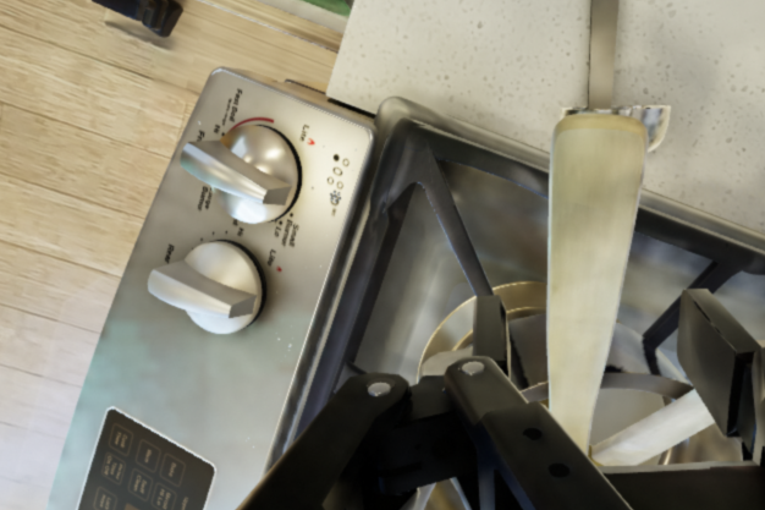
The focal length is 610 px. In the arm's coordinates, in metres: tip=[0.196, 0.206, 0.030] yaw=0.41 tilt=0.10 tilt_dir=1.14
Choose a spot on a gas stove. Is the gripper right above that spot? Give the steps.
Gas stove: pixel (405, 162)
Spot straight below the gripper: (567, 293)
Gap right in the picture ≈ -0.054 m
Gap up in the picture ≈ 0.030 m
Picture right, in the arm's axes = (cos(yaw), sin(yaw)) = (cos(0.41), sin(0.41)) = (0.917, 0.399)
Picture up, in the arm's axes = (-sin(yaw), cos(yaw)) = (-0.399, 0.917)
Move = gap right × picture right + gap up × picture up = -0.054 × (0.917, 0.399) + 0.030 × (-0.399, 0.917) = (-0.061, 0.006) m
Target = tip + move = (0.196, 0.206) + (-0.061, 0.006) = (0.135, 0.212) m
Distance to move = √((-0.061)² + 0.006²) = 0.061 m
Lined up (within 0.02 m)? 0.061 ≥ 0.02, so no
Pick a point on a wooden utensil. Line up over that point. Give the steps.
Wooden utensil: pixel (581, 307)
Spot straight below the gripper: (567, 293)
Gap right in the picture ≈ 0.004 m
Gap up in the picture ≈ -0.005 m
Picture right, in the arm's axes = (cos(yaw), sin(yaw)) = (cos(0.41), sin(0.41)) = (0.917, 0.399)
Picture up, in the arm's axes = (-sin(yaw), cos(yaw)) = (-0.399, 0.917)
Move = gap right × picture right + gap up × picture up = 0.004 × (0.917, 0.399) + (-0.005) × (-0.399, 0.917) = (0.006, -0.003) m
Target = tip + move = (0.196, 0.206) + (0.006, -0.003) = (0.202, 0.203) m
Distance to move = √(0.006² + (-0.003)²) = 0.007 m
Lined up before the move (within 0.02 m)? 0.007 < 0.02, so yes
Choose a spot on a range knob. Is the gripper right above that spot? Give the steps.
Range knob: pixel (216, 275)
Spot straight below the gripper: (567, 293)
Gap right in the picture ≈ -0.162 m
Gap up in the picture ≈ -0.028 m (measured in the arm's xy plane; from this camera angle, the point appears above the landing spot)
Picture right, in the arm's axes = (cos(yaw), sin(yaw)) = (cos(0.41), sin(0.41)) = (0.917, 0.399)
Picture up, in the arm's axes = (-sin(yaw), cos(yaw)) = (-0.399, 0.917)
Move = gap right × picture right + gap up × picture up = -0.162 × (0.917, 0.399) + (-0.028) × (-0.399, 0.917) = (-0.137, -0.090) m
Target = tip + move = (0.196, 0.206) + (-0.137, -0.090) = (0.059, 0.116) m
Distance to move = √((-0.137)² + (-0.090)²) = 0.164 m
Lined up (within 0.02 m)? 0.164 ≥ 0.02, so no
